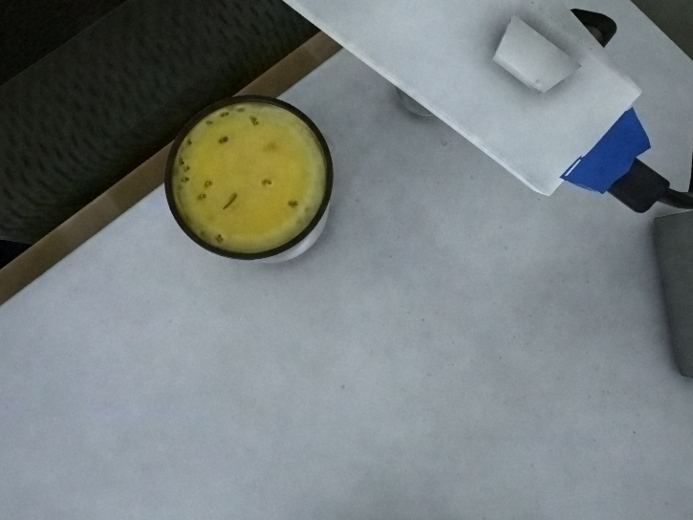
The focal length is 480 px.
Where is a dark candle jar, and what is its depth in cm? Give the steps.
Pixel: (252, 202)
Opposite edges: (166, 163), (331, 191)
Size in the image = √((331 - 166)² + (191 - 163)²) = 167 px
Actual size ≈ 8.8 cm
Depth = focal length · actual size / size in the image = 480 · 8.8 / 167 = 25.3 cm
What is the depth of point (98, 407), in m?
0.327
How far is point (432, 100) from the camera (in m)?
0.142
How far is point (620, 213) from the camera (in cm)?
35.1
